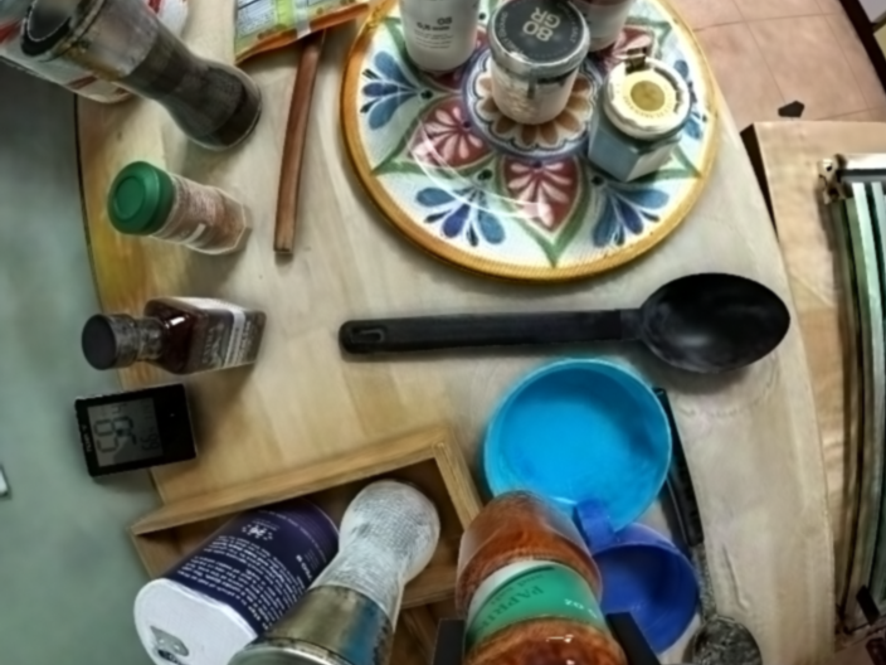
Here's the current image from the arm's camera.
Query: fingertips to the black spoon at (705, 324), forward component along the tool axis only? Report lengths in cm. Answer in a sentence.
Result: Measured along the approach axis, the fingertips are short of the black spoon at (705, 324) by 19.3 cm.
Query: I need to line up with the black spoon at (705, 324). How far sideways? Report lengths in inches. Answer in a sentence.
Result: The lateral move that lines the hand up with the black spoon at (705, 324) is 5.4 in right.
